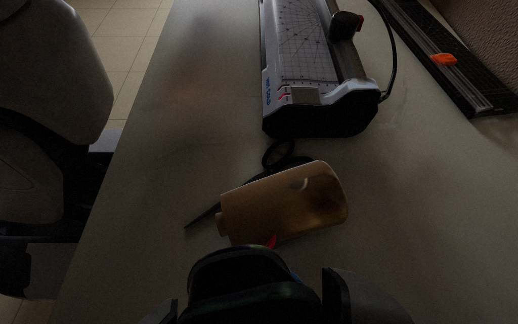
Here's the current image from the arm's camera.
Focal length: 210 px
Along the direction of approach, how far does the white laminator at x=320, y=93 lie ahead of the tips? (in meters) approximately 0.140 meters
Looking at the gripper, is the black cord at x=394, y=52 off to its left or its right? right
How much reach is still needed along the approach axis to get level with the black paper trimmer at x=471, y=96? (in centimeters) approximately 20.1 centimeters
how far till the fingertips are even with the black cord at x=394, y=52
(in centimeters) approximately 19.5 centimeters
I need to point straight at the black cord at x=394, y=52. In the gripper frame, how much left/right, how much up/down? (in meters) 0.205 meters to the right, 0.244 meters up
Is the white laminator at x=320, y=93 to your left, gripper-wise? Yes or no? no
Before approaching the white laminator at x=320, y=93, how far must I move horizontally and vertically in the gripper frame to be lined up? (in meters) 0.078 meters to the right, 0.161 meters up
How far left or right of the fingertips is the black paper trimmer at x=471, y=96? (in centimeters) 32.2 centimeters to the right
